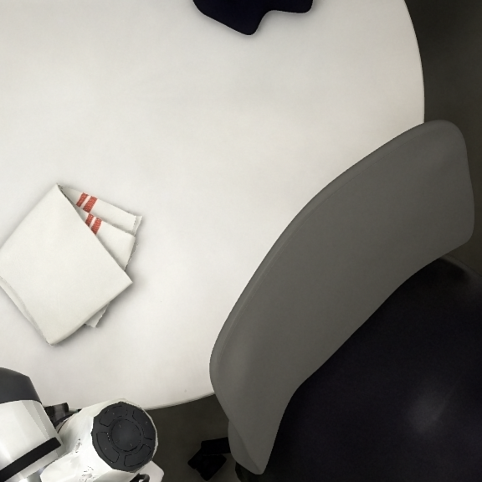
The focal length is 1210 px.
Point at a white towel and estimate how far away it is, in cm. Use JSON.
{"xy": [73, 274], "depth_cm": 166.7}
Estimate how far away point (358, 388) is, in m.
1.92
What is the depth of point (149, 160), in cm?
172.8
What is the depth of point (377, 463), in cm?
189.0
